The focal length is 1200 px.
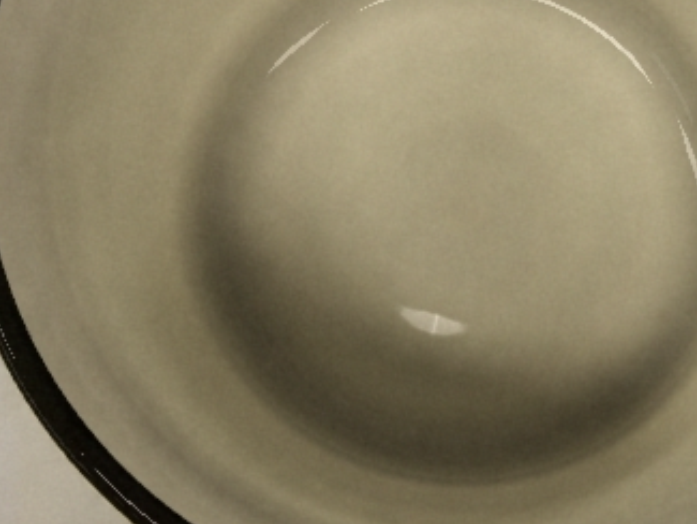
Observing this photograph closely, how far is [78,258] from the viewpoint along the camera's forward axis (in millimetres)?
122

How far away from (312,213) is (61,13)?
74 millimetres

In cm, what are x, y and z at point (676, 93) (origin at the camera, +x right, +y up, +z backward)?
(5.1, 2.6, -18.4)

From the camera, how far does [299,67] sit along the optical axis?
190mm

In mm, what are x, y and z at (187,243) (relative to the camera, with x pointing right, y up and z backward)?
(-23, 3, -177)

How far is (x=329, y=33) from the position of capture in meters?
0.190

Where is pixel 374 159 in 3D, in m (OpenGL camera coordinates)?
(0.004, 0.016, -0.188)

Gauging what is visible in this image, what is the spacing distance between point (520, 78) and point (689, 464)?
0.084 m

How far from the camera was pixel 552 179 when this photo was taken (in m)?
0.185

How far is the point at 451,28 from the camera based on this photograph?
0.189 meters

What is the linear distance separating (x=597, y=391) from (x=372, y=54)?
63 mm

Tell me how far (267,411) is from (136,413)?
51mm

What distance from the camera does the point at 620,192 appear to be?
18.5 cm

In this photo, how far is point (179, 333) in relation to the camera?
0.150 metres

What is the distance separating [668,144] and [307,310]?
0.203ft

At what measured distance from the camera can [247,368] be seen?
0.593 feet

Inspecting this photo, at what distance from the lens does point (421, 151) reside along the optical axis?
0.612 ft

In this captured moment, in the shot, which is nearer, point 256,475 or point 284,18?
point 256,475
